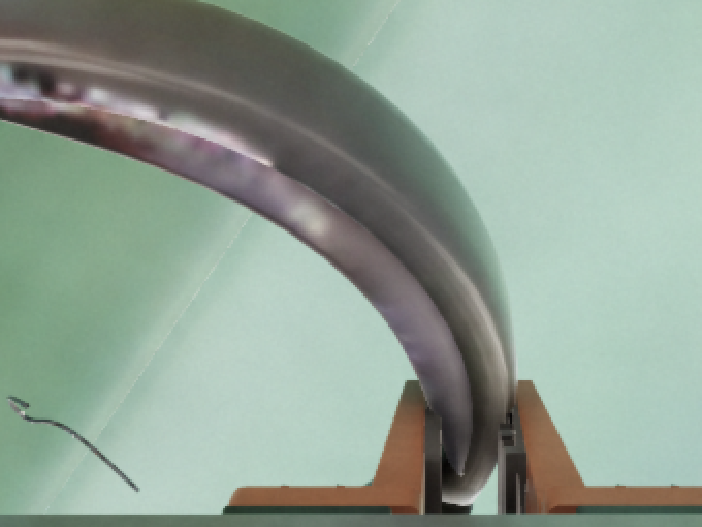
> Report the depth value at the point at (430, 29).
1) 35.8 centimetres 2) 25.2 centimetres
2
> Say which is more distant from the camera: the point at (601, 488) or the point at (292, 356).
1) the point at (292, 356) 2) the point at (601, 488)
1
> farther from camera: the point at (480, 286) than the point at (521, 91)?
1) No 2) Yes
1
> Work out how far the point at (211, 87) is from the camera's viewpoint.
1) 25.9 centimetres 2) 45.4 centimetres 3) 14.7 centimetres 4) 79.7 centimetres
3
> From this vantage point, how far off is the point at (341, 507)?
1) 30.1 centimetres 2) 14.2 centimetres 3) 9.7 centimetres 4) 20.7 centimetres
2
